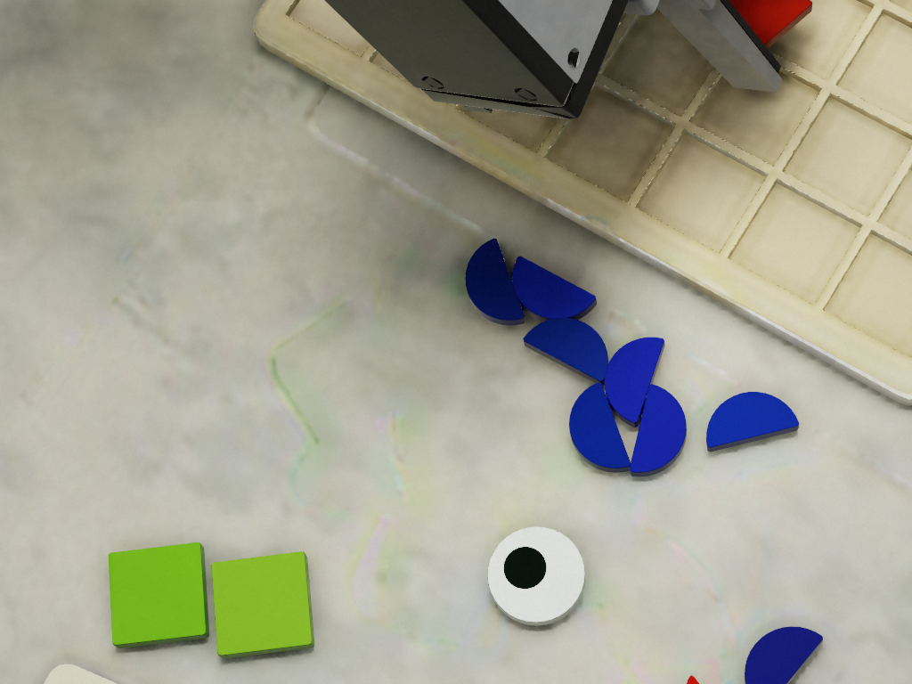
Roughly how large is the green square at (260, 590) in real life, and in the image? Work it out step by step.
Real span ≈ 2.6 cm
Opposite edges: (256, 556), (268, 652)
Span in the image = sqrt((268 - 256)^2 + (652 - 556)^2) = 97 px
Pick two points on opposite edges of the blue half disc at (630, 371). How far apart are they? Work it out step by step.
Real span ≈ 2.2 cm
Opposite edges: (616, 415), (642, 337)
Span in the image = sqrt((642 - 616)^2 + (415 - 337)^2) = 82 px
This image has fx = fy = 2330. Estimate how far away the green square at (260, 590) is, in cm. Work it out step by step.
Distance from the camera = focal length * real span / span in the image = 2330 * 2.6 / 97 = 62.5 cm
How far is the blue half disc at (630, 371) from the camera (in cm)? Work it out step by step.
Distance from the camera = focal length * real span / span in the image = 2330 * 2.2 / 82 = 62.5 cm
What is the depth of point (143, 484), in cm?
62.8
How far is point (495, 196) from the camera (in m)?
0.643
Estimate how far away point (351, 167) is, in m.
0.651
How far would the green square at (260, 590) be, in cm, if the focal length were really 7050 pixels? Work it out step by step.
Distance from the camera = focal length * real span / span in the image = 7050 * 2.6 / 97 = 189.0 cm
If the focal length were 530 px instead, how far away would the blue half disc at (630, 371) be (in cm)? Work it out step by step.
Distance from the camera = focal length * real span / span in the image = 530 * 2.2 / 82 = 14.2 cm
